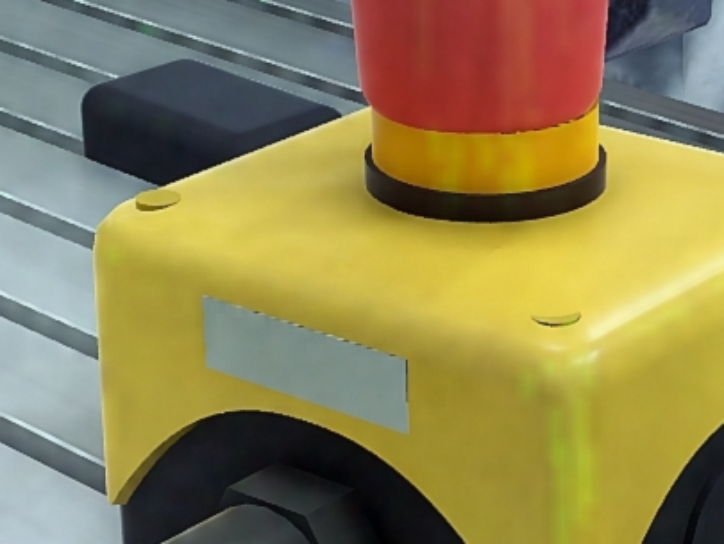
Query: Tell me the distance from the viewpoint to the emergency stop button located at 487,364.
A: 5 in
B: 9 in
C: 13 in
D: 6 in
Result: C
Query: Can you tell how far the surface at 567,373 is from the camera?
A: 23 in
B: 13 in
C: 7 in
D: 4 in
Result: B
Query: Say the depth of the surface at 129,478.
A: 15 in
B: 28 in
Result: A
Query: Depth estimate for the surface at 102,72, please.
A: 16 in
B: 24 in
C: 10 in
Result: B
